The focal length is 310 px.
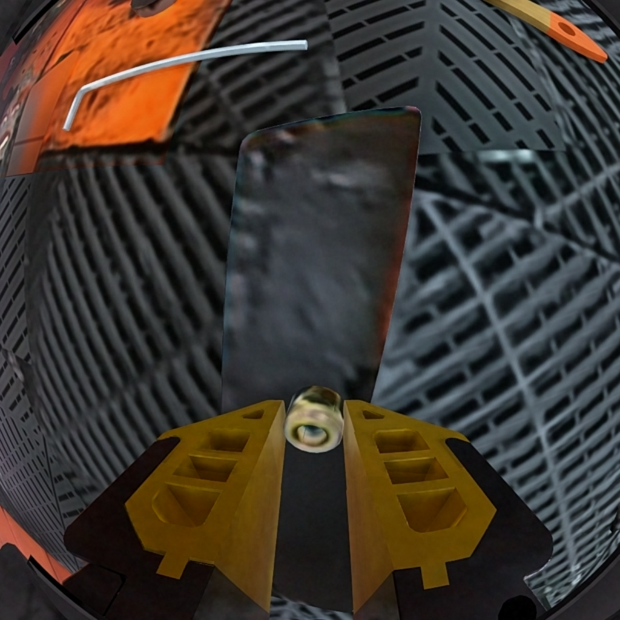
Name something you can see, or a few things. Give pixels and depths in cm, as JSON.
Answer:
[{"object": "dark strip", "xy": [300, 213], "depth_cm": 11.0}, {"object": "roller", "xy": [303, 430], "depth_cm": 9.3}]

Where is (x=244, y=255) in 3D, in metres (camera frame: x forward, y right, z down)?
(0.115, -0.024, -0.020)

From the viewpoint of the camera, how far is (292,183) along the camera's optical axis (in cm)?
11.0

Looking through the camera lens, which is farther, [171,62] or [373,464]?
[171,62]

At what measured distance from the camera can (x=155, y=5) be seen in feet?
0.392

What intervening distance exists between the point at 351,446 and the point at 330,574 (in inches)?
4.24

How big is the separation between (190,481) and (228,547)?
1.6 cm

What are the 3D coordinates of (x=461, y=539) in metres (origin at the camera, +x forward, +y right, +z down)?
(0.033, 0.022, 0.033)

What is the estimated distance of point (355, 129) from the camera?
105 millimetres

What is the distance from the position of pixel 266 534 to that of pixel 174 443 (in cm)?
3.1

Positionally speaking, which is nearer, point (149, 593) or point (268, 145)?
point (149, 593)

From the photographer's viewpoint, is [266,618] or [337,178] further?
[337,178]

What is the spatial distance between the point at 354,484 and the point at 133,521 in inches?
1.97

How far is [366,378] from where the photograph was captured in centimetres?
11.0

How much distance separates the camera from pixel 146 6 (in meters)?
0.117

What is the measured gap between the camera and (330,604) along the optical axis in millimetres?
120

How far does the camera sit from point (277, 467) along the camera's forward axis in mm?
80

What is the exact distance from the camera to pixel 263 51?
115 millimetres
